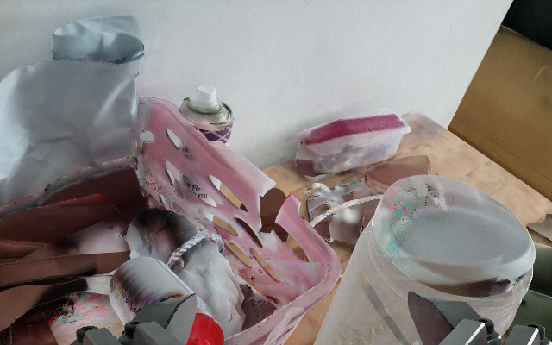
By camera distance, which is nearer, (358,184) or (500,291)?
(500,291)

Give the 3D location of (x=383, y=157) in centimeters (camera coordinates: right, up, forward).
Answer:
(15.7, 2.2, 80.8)

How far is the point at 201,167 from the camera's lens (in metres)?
0.483

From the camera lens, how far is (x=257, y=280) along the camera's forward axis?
1.614 ft

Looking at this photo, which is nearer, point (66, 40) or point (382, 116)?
point (66, 40)

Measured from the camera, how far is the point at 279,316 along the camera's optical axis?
37.1 cm

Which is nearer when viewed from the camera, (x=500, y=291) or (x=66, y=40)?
(x=500, y=291)

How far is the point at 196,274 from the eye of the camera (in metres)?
0.450

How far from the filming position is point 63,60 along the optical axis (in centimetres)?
39.7

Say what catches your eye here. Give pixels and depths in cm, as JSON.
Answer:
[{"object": "pink plastic basket", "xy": [293, 297], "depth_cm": 46.5}, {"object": "grey round lid", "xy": [429, 239], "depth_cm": 36.6}]

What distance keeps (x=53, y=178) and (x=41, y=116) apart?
0.069 metres

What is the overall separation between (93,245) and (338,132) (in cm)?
36.6

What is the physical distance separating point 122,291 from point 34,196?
0.465 feet

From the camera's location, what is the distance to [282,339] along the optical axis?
0.444 meters

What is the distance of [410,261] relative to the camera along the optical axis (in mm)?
351

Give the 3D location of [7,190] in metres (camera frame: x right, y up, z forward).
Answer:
(-0.210, -0.014, 0.433)

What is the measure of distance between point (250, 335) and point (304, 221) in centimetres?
11.4

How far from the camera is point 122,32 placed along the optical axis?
0.429 m
